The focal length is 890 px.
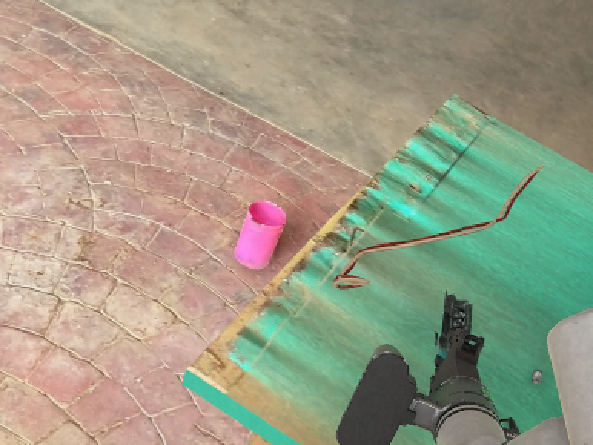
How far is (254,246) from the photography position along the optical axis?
2.252m

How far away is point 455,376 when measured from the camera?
82.8cm

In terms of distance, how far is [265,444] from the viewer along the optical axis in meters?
1.049

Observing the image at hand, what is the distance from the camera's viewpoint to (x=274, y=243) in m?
2.265

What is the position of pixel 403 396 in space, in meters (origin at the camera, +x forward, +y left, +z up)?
(0.768, -0.092, -0.150)

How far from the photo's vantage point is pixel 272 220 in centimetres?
230.7

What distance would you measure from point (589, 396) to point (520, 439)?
0.106 meters

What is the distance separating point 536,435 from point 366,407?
25.6 centimetres

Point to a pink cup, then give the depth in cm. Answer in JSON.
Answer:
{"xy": [268, 227], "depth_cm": 221.5}

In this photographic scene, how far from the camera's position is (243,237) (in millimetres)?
2262

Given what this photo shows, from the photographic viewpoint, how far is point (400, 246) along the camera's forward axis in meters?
0.886

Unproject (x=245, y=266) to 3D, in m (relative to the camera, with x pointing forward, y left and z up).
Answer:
(2.295, 0.132, -0.113)

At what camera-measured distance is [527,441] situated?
0.537m
